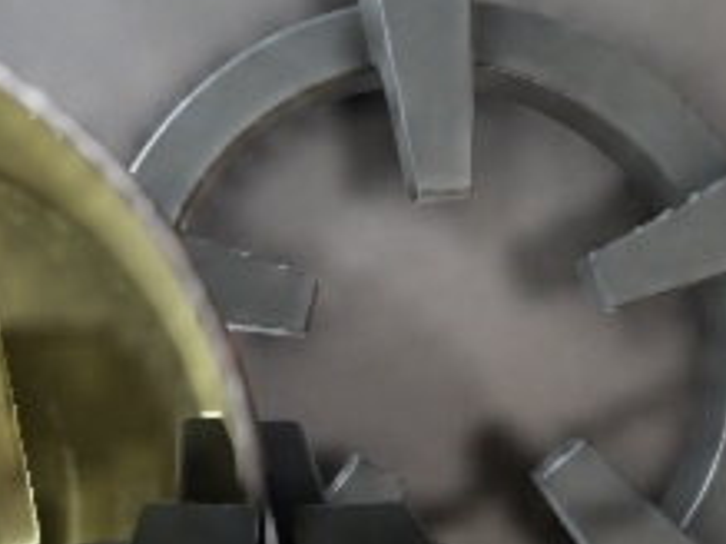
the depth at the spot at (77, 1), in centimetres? roughly 22.9 centimetres
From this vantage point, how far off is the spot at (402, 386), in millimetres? roughly 229 millimetres
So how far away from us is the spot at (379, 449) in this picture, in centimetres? roughly 22.7 centimetres
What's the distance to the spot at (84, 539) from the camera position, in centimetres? roughly 17.6 centimetres
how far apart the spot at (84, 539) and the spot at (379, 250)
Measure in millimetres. roughly 84 millimetres
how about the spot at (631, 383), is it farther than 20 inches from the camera no
